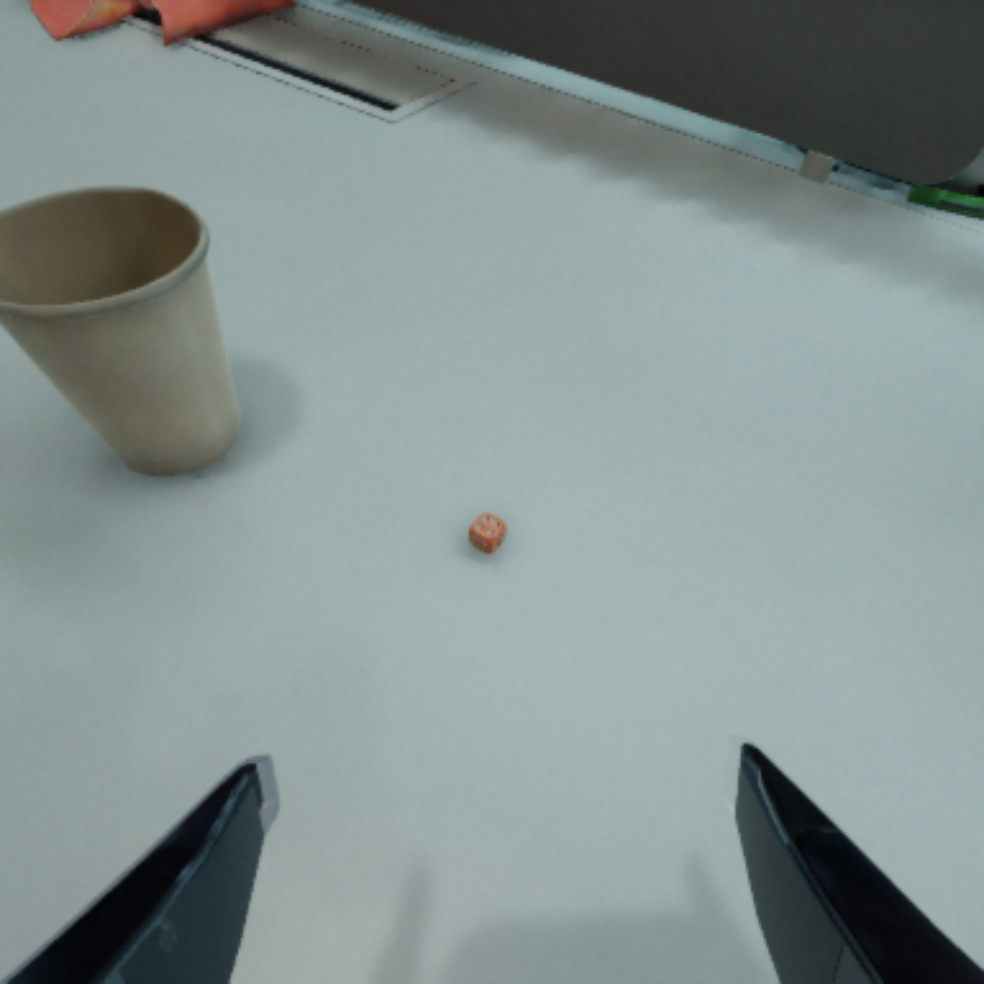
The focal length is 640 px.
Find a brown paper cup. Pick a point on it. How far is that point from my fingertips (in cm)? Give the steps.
Where the fingertips would meet: at (503, 764), depth ≈ 10.6 cm
Brown paper cup: at (175, 403), depth ≈ 24.5 cm
Ahead = object depth − fingertip depth = 24.5 − 10.6 = 13.9 cm
Right of the fingertips ≈ -13.4 cm
Down from the fingertips ≈ -7.9 cm
Total distance = √(ahead² + right² + down²) = √(13.9² + (-13.4)² + (-7.9)²) = 20.9 cm
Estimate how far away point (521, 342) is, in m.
0.355
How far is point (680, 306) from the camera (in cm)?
39.1
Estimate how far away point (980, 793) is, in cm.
22.5
